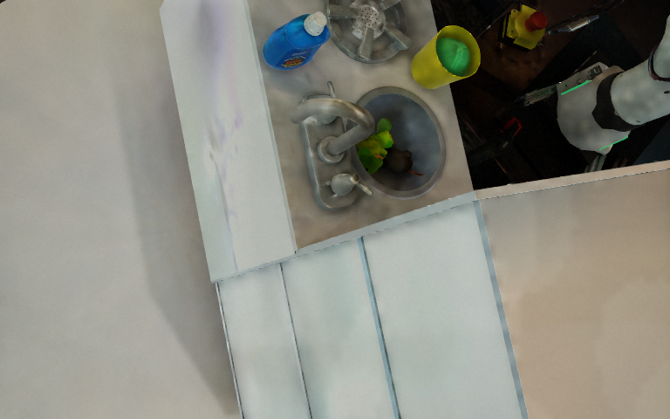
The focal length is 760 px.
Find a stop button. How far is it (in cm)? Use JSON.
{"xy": [516, 36], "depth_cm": 162.3}
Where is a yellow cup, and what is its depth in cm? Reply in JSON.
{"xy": [426, 76], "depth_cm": 109.4}
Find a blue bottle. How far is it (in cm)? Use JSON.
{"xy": [295, 40], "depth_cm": 94.7}
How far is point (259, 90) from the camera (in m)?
1.03
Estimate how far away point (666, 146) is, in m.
1.82
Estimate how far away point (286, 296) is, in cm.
106.9
